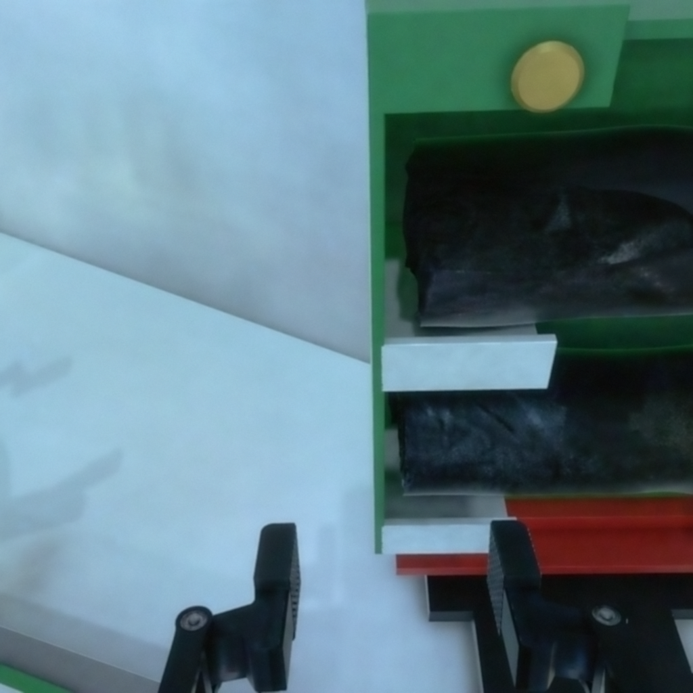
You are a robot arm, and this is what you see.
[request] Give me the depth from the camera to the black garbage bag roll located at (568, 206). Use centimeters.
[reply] 16.3
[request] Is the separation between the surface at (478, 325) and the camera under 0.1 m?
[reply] nope
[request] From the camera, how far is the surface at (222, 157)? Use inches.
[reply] 17.0
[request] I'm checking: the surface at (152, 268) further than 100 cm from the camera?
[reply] nope
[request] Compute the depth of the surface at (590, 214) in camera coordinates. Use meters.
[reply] 0.163
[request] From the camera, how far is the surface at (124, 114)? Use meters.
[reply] 0.452
